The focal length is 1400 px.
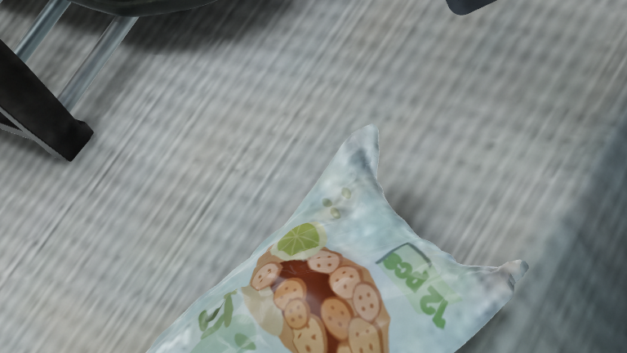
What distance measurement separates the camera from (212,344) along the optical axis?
520 mm

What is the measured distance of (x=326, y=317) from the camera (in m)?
0.509

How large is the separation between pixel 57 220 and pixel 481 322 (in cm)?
26.2

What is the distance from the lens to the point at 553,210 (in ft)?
1.771

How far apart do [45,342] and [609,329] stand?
25.3cm

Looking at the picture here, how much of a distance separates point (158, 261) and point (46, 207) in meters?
0.090

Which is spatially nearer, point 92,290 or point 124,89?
point 92,290

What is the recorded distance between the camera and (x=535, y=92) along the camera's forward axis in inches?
22.81

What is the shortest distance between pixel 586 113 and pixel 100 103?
0.888ft

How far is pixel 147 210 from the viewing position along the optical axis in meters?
0.654

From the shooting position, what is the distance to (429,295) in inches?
19.91

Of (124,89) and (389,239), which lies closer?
(389,239)

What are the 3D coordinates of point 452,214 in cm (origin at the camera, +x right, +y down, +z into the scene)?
(5.6, 1.5, 56.3)

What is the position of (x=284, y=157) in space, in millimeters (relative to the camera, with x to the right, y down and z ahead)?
(-13, -9, 630)

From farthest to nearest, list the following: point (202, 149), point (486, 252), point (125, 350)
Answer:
point (202, 149)
point (125, 350)
point (486, 252)

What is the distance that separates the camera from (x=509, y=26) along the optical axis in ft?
1.998

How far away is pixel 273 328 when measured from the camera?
1.680ft
